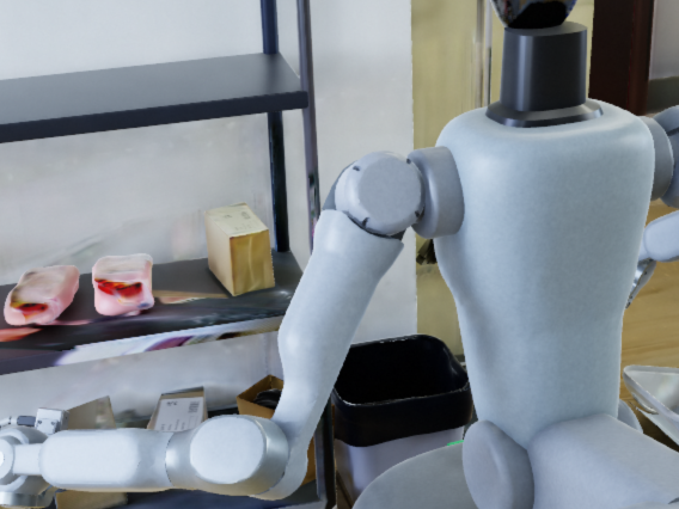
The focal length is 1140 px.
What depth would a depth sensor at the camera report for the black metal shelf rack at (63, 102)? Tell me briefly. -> Estimated at 169 cm.
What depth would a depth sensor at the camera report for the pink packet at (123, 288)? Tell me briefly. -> Estimated at 181 cm.
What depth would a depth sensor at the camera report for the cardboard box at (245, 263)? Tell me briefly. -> Estimated at 188 cm.
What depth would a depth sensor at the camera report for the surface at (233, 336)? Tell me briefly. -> Estimated at 181 cm.
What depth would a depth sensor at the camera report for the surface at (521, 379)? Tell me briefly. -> Estimated at 144 cm.
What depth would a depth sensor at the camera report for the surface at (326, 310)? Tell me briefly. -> Estimated at 135 cm.
